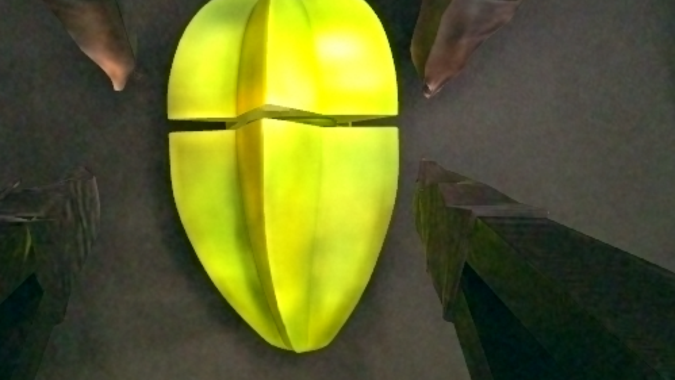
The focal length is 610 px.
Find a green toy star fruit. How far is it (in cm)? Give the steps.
Position in the image: (295, 58)
Edge pixels: (176, 53), (389, 48)
Span in pixels = sqrt((389 - 176)^2 + (53 - 48)^2) = 213 px
Real span ≈ 4.6 cm
Depth = focal length * real span / span in pixels = 610 * 4.6 / 213 = 13.2 cm
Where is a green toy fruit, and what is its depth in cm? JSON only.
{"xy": [257, 199], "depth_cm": 11.5}
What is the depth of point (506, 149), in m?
0.16
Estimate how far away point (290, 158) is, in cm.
11.6
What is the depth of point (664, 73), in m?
0.16
